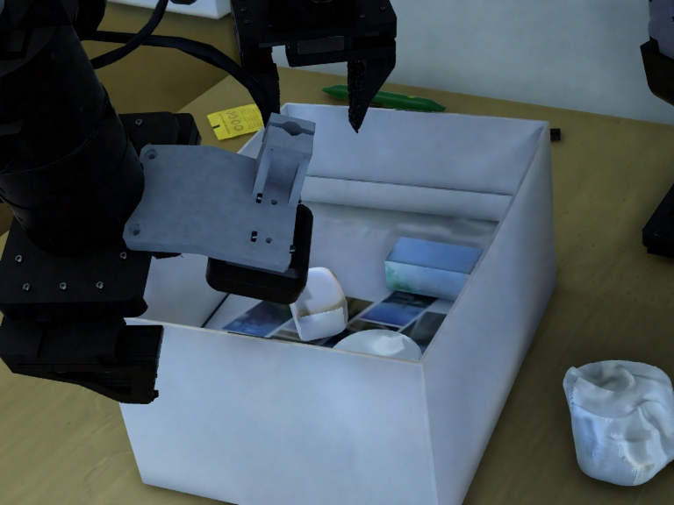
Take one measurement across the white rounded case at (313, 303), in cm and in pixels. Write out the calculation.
Real span: about 3.9 cm
Edges: (291, 311), (343, 294)
Apparent span = sqrt((343 - 291)^2 + (311 - 294)^2) = 55 px
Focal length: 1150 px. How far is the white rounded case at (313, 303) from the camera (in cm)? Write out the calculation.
Distance from the camera = focal length * real span / apparent span = 1150 * 3.9 / 55 = 81.5 cm
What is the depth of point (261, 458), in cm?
72.8
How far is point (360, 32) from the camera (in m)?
0.735
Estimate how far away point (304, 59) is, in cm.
73.9
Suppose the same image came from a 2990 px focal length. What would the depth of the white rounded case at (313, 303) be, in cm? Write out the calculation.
Distance from the camera = focal length * real span / apparent span = 2990 * 3.9 / 55 = 212.0 cm
